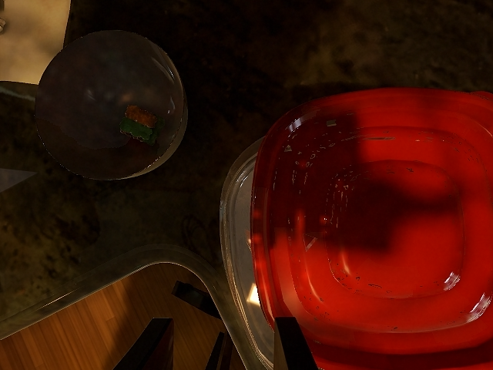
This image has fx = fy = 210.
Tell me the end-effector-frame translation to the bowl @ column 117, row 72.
In the end effector's own frame, reaching the bowl @ column 117, row 72 takes a move of 118 mm to the left, 171 mm up and 121 mm forward.
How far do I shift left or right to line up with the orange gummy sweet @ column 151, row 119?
The lateral offset of the orange gummy sweet @ column 151, row 119 from the gripper fingertips is 86 mm to the left.
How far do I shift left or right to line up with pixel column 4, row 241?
The lateral offset of pixel column 4, row 241 from the gripper fingertips is 253 mm to the left.
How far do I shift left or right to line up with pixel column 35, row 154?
The lateral offset of pixel column 35, row 154 from the gripper fingertips is 224 mm to the left.
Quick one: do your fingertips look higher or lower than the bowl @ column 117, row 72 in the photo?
The fingertips are lower in the photo.
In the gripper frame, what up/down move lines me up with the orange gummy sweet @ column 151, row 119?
The up/down move of the end effector in its own frame that lines it up with the orange gummy sweet @ column 151, row 119 is 126 mm up.
